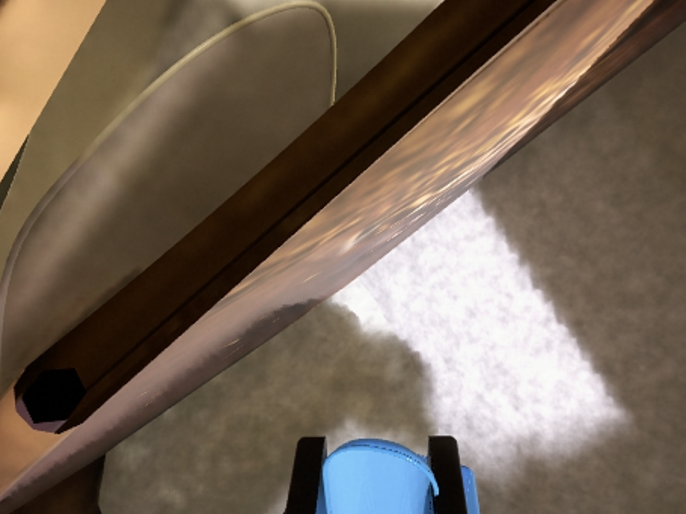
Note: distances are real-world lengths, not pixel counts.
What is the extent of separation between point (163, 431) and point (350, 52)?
0.18 m

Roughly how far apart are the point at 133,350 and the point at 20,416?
78 millimetres

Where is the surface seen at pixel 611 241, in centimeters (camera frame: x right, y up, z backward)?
(8.4, 0.5, -18.6)

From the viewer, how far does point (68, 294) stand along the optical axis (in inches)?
11.39

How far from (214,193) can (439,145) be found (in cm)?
22.9

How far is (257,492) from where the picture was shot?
23.9 cm

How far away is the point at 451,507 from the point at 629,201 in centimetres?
11.1

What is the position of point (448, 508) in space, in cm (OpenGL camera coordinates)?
(2.1, -5.0, -12.0)

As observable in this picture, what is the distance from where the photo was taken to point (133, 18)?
0.795 feet

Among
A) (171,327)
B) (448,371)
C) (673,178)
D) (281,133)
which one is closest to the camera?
(171,327)

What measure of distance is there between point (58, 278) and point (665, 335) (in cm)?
24.9

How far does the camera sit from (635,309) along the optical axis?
0.19 meters

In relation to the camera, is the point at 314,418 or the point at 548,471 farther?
the point at 314,418

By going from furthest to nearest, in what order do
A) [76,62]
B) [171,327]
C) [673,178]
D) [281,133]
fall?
[281,133] → [76,62] → [673,178] → [171,327]

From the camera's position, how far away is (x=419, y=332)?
230mm

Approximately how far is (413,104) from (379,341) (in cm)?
18.2

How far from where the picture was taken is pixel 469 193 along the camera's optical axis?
0.21 meters

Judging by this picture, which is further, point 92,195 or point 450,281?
point 92,195

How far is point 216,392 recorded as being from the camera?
0.24 m

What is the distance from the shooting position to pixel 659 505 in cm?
19.8

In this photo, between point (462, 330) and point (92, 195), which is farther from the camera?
point (92, 195)

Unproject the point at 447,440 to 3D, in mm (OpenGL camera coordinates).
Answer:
(24, -42, -138)

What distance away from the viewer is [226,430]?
0.785ft
